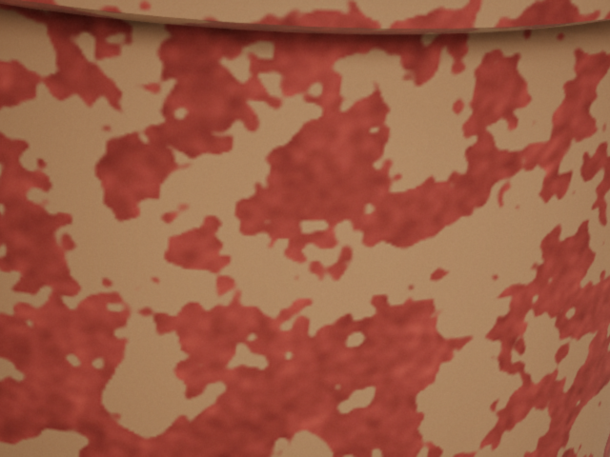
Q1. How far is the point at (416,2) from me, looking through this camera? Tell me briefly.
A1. I'd say 0.23m.

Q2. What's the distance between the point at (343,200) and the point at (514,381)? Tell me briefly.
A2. Looks like 0.06m.

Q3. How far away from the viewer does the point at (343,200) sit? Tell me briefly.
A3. Somewhere near 0.25m.

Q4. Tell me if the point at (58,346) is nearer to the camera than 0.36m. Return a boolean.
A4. true

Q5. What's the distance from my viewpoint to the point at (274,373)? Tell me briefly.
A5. I'd estimate 0.26m.

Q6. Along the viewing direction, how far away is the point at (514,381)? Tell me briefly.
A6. I'd say 0.28m.

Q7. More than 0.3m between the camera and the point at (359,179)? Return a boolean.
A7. false

